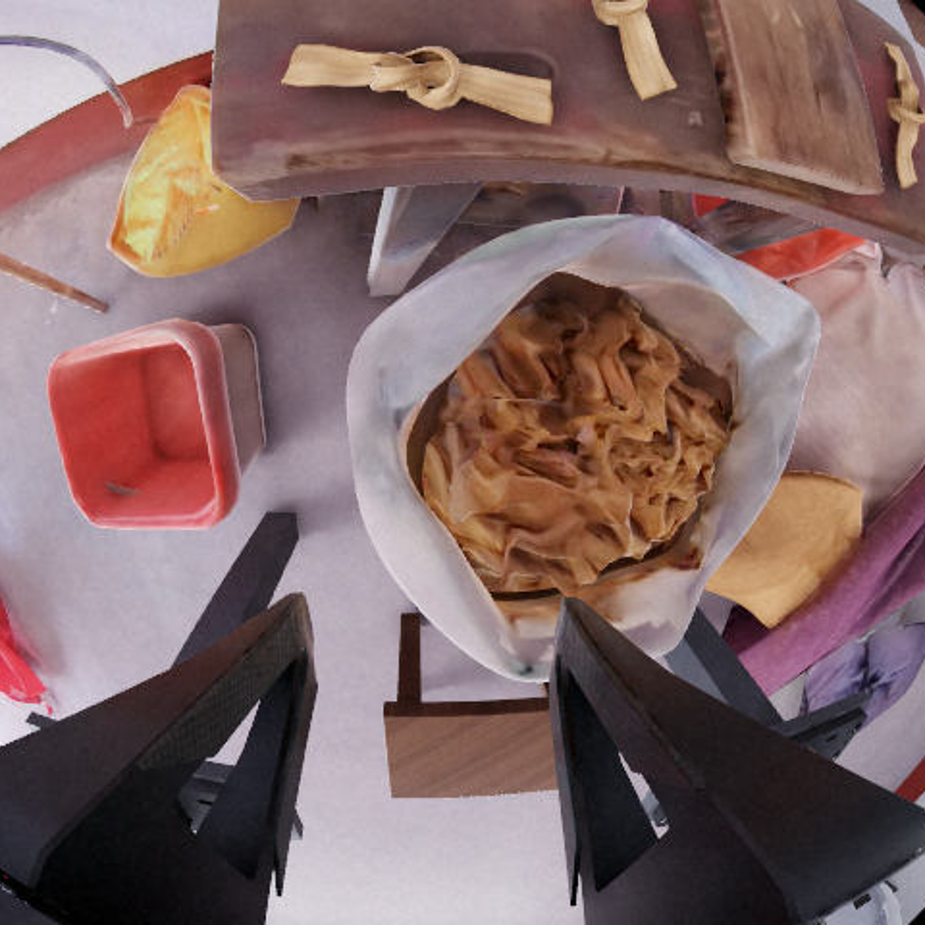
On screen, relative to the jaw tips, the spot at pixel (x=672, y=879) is lower.
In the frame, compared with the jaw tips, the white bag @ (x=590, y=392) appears higher.
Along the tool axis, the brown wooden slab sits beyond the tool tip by 7.6 centimeters.
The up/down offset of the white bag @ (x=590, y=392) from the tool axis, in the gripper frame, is 1.7 centimeters down.
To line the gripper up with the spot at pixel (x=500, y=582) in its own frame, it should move 4.8 centimeters to the right and 18.0 centimeters down.
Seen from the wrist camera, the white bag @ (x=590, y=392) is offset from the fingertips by 10.1 centimeters to the right.
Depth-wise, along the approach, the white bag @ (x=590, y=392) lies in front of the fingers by 22.7 centimeters.
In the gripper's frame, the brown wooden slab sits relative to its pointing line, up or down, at 15.3 centimeters up.
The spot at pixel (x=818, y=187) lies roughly 21.6 centimeters from the fingertips.
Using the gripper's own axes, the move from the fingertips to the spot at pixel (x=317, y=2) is 4.0 centimeters to the left, 16.8 centimeters up and 8.6 centimeters forward.
